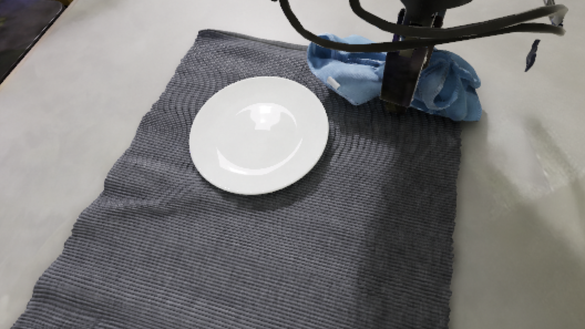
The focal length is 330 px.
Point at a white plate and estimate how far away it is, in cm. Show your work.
Location: (279, 148)
Edge pixels: (189, 135), (327, 135)
Apparent span = 327 - 189 = 138 px
Real span ≈ 13.9 cm
Distance = focal length · real span / apparent span = 330 · 13.9 / 138 = 33.2 cm
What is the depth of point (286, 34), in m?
0.419
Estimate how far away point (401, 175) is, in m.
0.314
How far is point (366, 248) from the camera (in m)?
0.281
